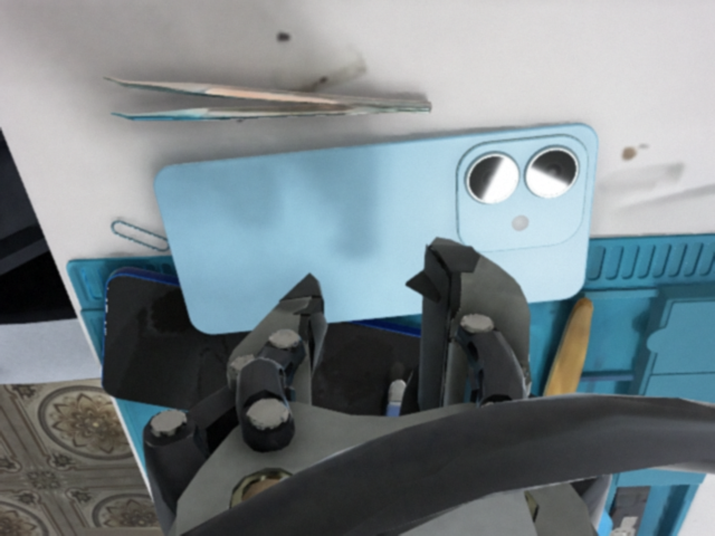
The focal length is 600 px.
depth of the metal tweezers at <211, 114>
~0.205 meters
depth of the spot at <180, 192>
~0.221 meters
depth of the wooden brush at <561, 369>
~0.267 meters
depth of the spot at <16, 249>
~0.703 meters
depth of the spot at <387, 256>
~0.237 meters
